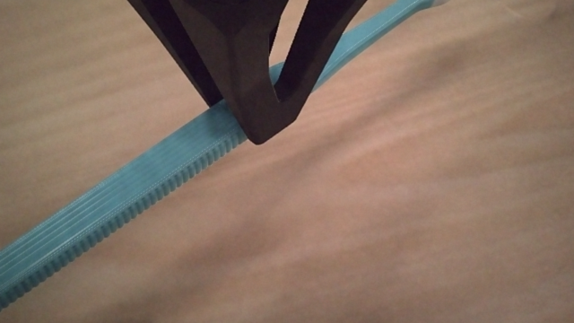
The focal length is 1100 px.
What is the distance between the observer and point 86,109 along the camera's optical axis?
1.072 ft

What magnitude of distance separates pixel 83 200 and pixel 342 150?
0.087 m

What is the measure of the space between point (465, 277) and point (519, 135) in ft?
0.179

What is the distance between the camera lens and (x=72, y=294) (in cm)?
28.4

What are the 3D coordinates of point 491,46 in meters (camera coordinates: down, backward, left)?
(-0.036, -0.347, -0.064)

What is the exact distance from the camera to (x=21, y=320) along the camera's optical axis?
0.278 m

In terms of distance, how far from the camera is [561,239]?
0.974ft

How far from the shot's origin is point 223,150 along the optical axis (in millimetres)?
274

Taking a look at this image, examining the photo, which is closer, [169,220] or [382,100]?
[169,220]

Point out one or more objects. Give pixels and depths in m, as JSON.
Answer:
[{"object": "blue toothbrush", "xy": [30, 249], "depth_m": 0.250}]

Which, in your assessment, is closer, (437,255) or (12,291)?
(12,291)

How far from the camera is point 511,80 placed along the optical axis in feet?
1.104

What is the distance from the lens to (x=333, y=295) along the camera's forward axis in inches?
11.19

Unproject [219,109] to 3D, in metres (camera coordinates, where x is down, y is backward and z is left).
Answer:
(-0.013, -0.279, 0.017)

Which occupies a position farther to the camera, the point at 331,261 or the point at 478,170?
the point at 478,170

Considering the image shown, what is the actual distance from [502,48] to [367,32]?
0.205ft

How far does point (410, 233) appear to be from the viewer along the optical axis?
29.8cm

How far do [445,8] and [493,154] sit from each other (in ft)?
0.209
